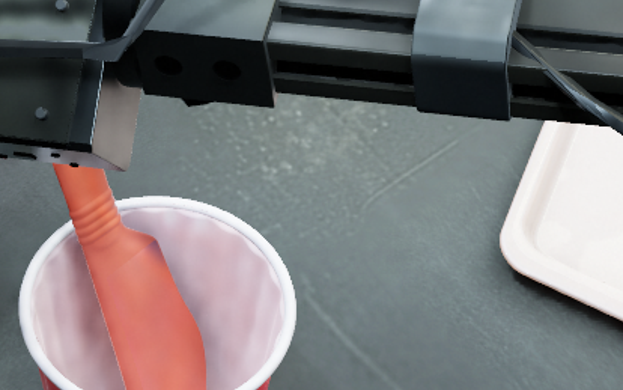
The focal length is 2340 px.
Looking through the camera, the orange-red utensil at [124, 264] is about 878 mm away.
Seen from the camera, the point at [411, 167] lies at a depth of 1033 mm.
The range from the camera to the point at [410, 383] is 966 mm.
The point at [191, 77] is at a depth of 590 mm.
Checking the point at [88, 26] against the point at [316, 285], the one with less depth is the point at [88, 26].
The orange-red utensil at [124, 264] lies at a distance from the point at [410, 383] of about 151 mm.
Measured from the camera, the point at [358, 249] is 1005 mm away.
